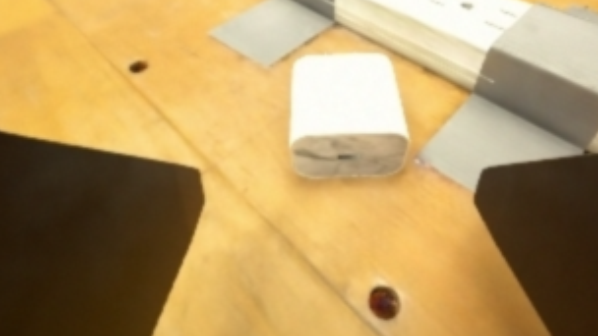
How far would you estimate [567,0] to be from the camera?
0.664 feet

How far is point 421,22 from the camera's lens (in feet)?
0.521

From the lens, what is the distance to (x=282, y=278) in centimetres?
12.8

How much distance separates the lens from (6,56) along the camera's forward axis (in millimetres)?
202

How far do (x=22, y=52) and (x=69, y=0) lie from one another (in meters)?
0.052

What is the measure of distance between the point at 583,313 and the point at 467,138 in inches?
3.73

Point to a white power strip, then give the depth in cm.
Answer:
(447, 44), 15.7 cm

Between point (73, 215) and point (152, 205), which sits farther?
point (152, 205)

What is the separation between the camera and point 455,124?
0.510ft

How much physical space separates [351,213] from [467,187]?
4.4cm

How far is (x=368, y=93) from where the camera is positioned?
0.133 metres

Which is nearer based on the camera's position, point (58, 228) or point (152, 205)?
point (58, 228)

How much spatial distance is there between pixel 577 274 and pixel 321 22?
0.172 m

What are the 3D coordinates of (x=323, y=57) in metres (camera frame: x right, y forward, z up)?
(0.011, 0.146, 0.046)

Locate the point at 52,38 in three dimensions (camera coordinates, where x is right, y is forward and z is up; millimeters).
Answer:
(-139, 209, 76)

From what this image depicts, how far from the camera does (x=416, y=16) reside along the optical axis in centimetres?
16.0

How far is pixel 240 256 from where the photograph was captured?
0.133m

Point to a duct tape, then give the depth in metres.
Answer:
[536,73], 0.136 metres

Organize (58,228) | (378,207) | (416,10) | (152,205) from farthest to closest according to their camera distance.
(416,10)
(378,207)
(152,205)
(58,228)
